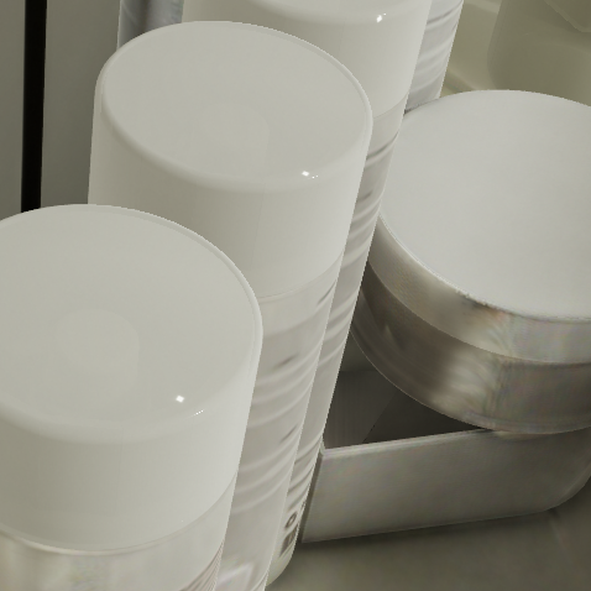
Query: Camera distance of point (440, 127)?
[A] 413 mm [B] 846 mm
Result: [A] 413 mm
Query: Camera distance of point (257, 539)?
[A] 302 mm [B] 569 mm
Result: [A] 302 mm
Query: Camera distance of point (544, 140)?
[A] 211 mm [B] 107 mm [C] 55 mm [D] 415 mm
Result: [D] 415 mm
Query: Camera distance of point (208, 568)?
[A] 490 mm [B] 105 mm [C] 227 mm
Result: [C] 227 mm
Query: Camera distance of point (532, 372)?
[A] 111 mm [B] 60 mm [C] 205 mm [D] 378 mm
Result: [D] 378 mm
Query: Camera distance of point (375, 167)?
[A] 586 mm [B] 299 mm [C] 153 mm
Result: [B] 299 mm
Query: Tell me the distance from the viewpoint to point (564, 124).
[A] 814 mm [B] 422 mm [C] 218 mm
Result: [B] 422 mm
